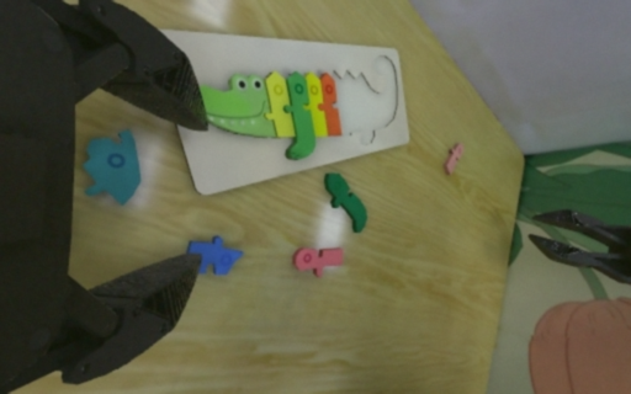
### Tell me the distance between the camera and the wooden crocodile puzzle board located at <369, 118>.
That's 34.3 cm.

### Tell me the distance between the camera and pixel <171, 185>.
That's 21.6 cm.

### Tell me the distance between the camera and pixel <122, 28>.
That's 9.7 cm.

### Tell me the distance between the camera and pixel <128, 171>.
That's 19.2 cm.

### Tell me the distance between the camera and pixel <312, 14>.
That's 28.9 cm.

